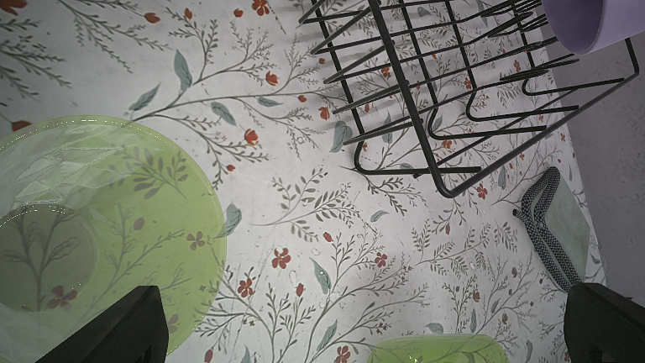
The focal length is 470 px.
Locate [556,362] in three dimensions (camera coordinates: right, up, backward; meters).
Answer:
(0.286, -0.221, -0.569)

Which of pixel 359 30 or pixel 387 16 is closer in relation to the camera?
pixel 359 30

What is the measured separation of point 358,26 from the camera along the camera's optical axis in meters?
0.44

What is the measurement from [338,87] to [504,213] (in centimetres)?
27.0

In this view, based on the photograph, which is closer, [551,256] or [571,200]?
[551,256]

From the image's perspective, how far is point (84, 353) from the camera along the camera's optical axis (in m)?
0.07

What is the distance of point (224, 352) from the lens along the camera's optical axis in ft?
1.02

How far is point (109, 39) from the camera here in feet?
0.97

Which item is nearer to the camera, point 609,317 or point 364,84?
point 609,317

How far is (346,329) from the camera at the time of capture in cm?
37.7

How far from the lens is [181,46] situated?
0.33 metres

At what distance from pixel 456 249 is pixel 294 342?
0.22 meters

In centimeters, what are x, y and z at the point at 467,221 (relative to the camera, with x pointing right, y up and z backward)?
(15.6, -4.3, -50.1)

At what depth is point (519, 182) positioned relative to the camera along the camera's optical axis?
1.905 ft

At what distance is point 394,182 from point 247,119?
6.31 inches

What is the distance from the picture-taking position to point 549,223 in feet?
1.89

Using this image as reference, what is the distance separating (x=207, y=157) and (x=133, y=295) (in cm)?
23.5
